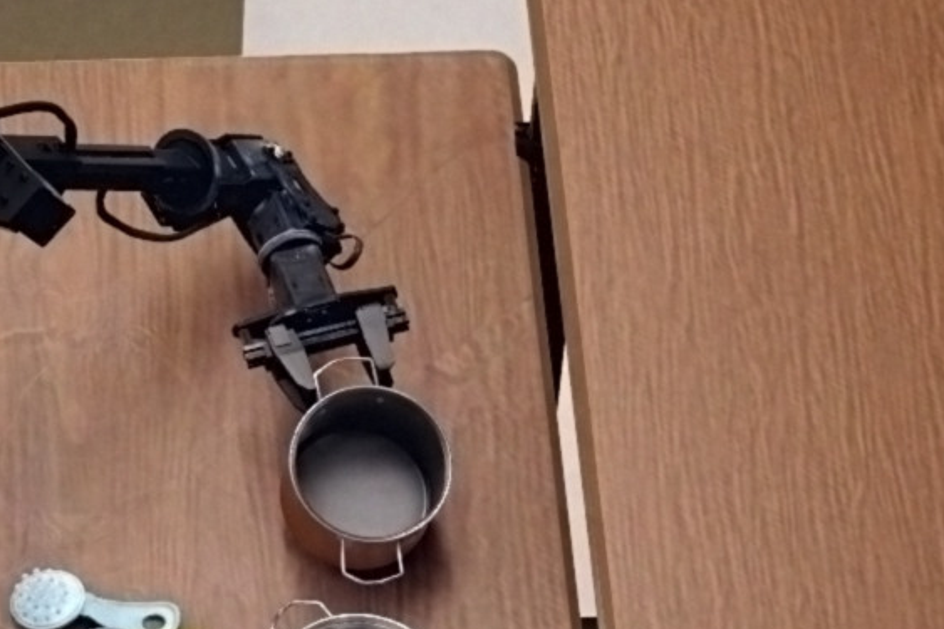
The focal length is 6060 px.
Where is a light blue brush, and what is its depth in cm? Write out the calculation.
Pixel: (56, 594)
Endpoints: (10, 598), (179, 610)
Size in pixels = sqrt((179 - 10)^2 + (610 - 598)^2) = 169 px
True size: about 9.9 cm
Distance from the camera = focal length * true size / size in pixels = 6060 * 9.9 / 169 = 355.0 cm
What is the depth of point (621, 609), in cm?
340.6
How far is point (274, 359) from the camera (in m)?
3.558
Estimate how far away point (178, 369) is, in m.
3.664
